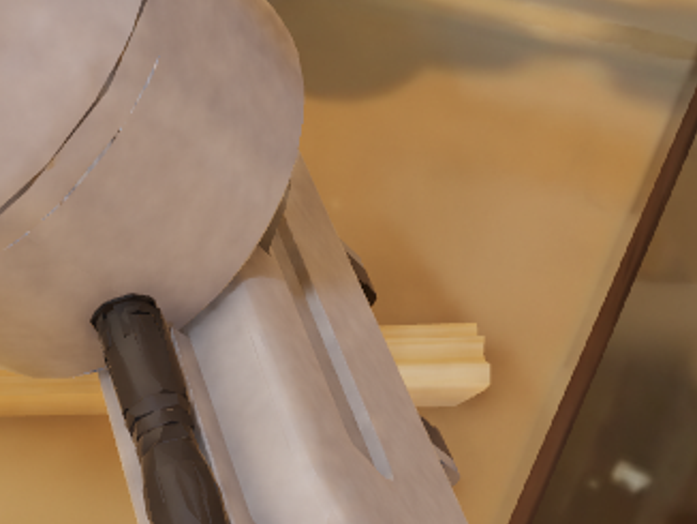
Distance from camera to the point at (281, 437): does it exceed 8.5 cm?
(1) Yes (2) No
1
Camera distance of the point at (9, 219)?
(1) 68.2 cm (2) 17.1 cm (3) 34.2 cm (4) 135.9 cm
2
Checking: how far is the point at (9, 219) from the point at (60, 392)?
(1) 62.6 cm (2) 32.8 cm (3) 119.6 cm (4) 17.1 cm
4
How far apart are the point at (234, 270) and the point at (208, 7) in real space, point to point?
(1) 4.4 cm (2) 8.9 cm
1
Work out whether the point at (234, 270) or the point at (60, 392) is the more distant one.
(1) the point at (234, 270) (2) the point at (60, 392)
2
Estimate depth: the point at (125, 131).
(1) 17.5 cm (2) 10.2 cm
1
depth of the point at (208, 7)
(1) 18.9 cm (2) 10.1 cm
1
